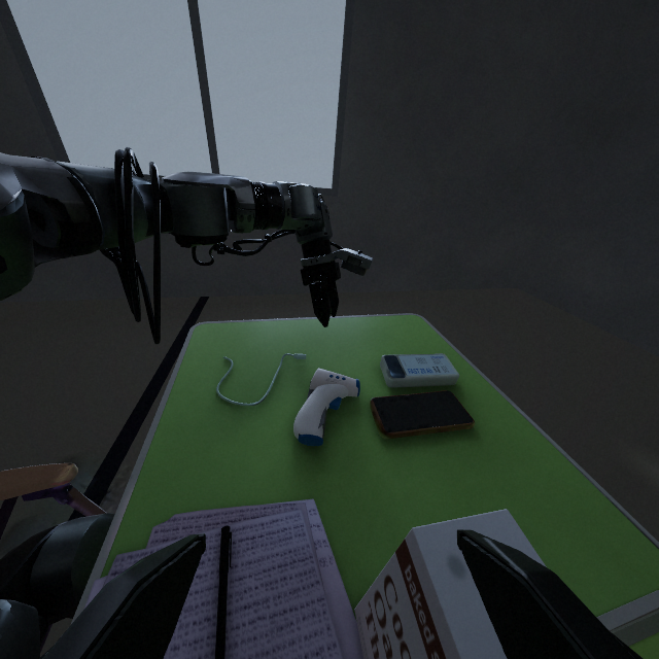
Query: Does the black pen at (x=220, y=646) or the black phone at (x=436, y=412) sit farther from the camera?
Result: the black phone
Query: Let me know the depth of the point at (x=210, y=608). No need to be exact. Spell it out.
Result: twenty-three centimetres
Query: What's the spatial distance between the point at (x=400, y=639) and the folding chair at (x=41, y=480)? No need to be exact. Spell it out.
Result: fifty-one centimetres
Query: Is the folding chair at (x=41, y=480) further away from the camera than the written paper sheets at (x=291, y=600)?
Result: yes
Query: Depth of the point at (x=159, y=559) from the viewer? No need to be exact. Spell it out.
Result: seven centimetres
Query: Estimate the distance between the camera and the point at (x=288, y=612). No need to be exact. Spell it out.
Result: twenty-three centimetres
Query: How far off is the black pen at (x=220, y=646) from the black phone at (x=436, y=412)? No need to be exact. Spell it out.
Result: thirty-seven centimetres
